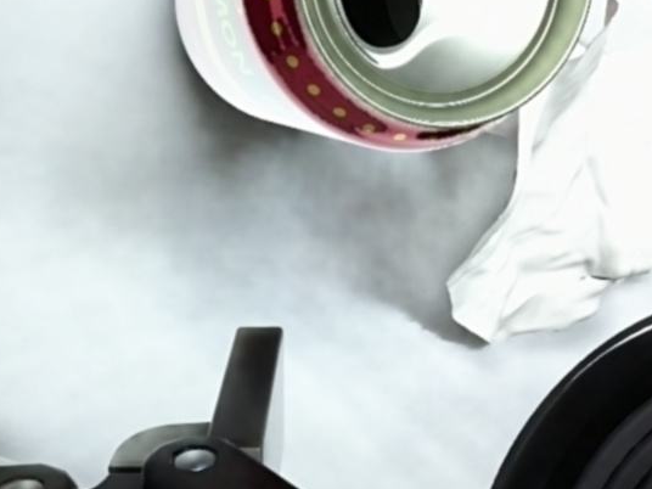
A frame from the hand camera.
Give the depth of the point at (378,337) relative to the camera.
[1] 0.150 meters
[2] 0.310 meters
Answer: 2
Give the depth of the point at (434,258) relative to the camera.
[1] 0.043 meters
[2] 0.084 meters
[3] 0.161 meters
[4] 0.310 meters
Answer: 4
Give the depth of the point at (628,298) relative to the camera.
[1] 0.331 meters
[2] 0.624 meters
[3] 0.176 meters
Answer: 1
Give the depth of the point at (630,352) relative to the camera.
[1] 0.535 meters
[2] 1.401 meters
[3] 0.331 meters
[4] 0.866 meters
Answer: 3
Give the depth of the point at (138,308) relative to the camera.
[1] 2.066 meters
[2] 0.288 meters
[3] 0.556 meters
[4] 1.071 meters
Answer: 2
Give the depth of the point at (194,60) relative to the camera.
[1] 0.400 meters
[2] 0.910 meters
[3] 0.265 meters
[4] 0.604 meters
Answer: 3
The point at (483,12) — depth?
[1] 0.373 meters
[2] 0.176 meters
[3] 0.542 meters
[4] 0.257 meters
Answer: 2
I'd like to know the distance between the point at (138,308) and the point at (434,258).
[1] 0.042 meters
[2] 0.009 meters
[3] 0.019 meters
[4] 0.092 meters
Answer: 4
